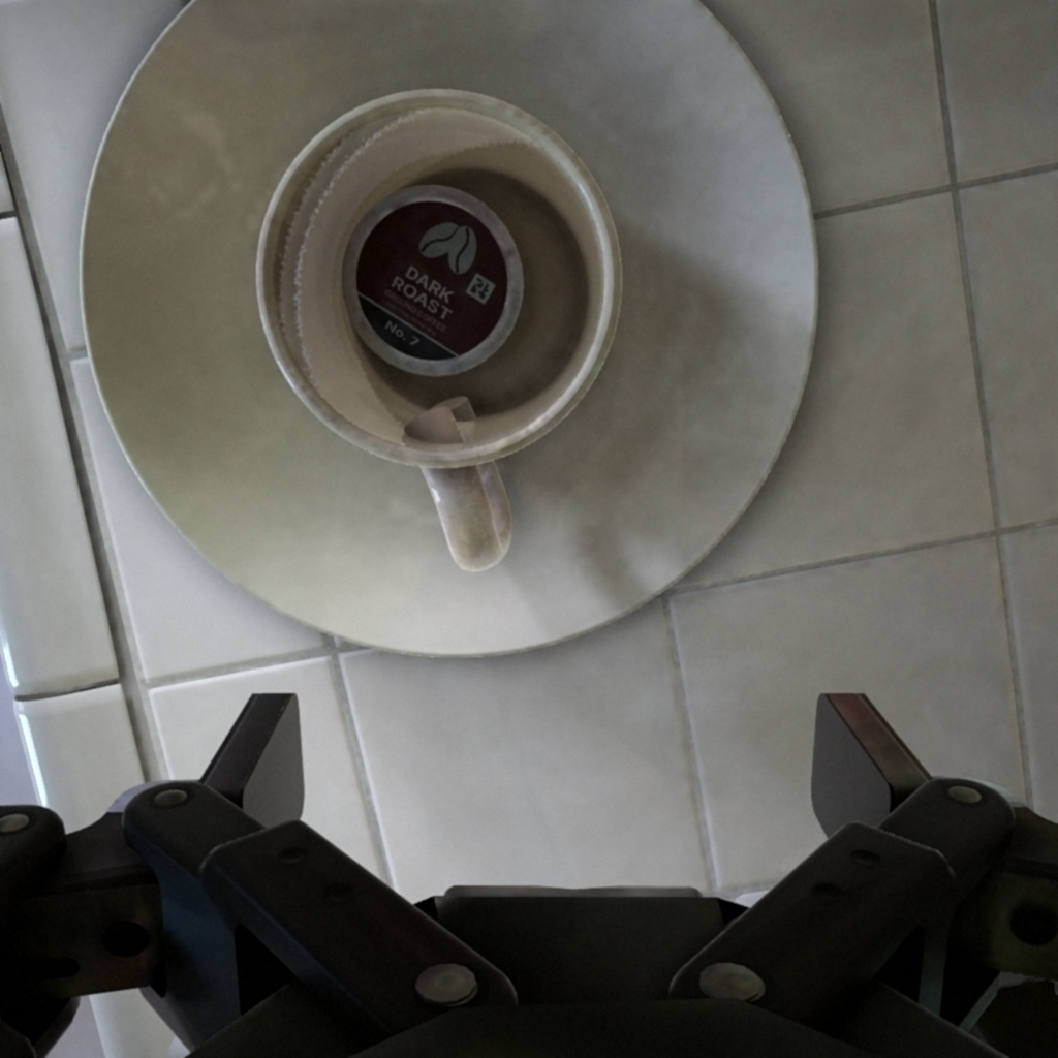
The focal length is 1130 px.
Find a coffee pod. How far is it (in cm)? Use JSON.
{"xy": [419, 269], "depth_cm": 29.8}
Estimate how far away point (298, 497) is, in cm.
35.7
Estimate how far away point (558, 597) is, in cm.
35.3
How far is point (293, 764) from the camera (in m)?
0.183
